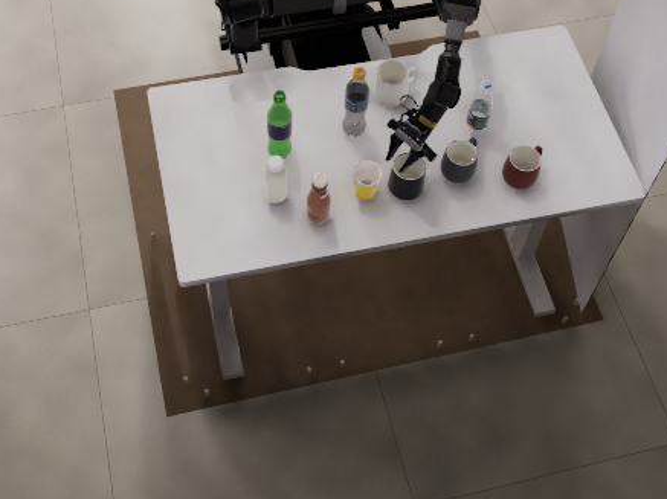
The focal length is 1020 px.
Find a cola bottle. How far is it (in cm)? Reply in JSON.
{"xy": [353, 98], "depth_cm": 253.0}
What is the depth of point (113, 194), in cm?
336.1
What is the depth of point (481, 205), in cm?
256.9
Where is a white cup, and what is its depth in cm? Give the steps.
Position in the image: (397, 86)
Edges: (385, 105), (401, 62)
Span in the image = √((401 - 385)² + (105 - 62)²) = 46 px
Physical span ≈ 11.9 cm
Depth = focal length · physical span / span in the image = 1020 · 11.9 / 46 = 263.9 cm
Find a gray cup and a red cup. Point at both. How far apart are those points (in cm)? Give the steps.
Gray cup: at (460, 154), depth ≈ 262.0 cm
Red cup: at (516, 170), depth ≈ 253.7 cm
Offset in the image plane ≈ 13.5 cm
Depth offset = 262.0 - 253.7 = 8.3 cm
Distance = √(offset in the image plane² + depth offset²) = √(13.5² + 8.3²) = 15.8 cm
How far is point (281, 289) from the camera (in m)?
3.188
